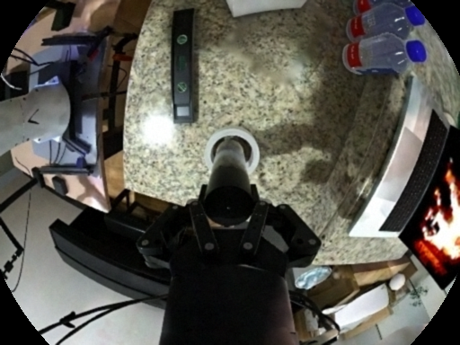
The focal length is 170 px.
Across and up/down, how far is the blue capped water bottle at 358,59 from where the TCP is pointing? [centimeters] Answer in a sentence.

The move is 21.9 centimeters to the right and 19.9 centimeters up.

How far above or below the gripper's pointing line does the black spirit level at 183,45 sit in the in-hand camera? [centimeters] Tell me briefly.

Target offset 20.7 centimeters up.

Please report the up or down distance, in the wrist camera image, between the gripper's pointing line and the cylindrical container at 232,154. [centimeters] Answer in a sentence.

The cylindrical container at 232,154 is 2.7 centimeters up.

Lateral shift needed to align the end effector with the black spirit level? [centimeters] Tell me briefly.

Roughly 7.9 centimeters to the left.

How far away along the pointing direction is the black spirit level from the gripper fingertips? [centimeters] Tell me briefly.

Approximately 13.0 centimeters.

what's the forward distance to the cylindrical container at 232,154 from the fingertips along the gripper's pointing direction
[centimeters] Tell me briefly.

Around 5.4 centimeters forward.

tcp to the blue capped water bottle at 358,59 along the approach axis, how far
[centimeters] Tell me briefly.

7.4 centimeters more.

